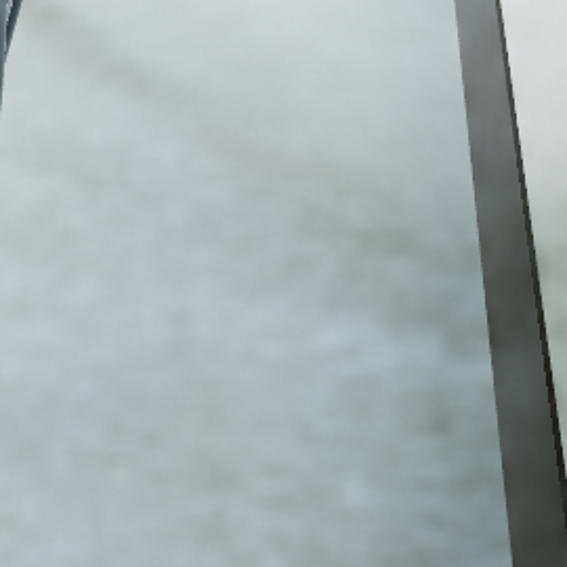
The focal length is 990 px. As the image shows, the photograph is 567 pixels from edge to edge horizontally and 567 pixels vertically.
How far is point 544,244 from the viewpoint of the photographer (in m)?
1.337

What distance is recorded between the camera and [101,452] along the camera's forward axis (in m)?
1.062

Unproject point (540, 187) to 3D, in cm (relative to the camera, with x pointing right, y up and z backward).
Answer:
(33.5, 12.6, -137.8)

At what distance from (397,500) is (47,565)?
43.0cm

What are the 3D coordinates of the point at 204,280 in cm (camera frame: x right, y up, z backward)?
(-9.9, 0.4, -123.3)

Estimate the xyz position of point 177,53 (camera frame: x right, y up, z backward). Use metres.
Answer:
(-0.152, 0.328, -1.408)

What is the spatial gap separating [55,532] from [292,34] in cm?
86.3

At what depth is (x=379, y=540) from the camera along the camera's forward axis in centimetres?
115.7

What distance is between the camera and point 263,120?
4.632 feet

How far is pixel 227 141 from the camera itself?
136.4 centimetres

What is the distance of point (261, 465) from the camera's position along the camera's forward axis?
1.139 meters

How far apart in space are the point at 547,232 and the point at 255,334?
1.340 ft

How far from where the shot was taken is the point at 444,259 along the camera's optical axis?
4.665ft

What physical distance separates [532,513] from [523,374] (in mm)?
175

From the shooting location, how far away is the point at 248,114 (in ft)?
4.613

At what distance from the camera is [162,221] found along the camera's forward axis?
125.1cm
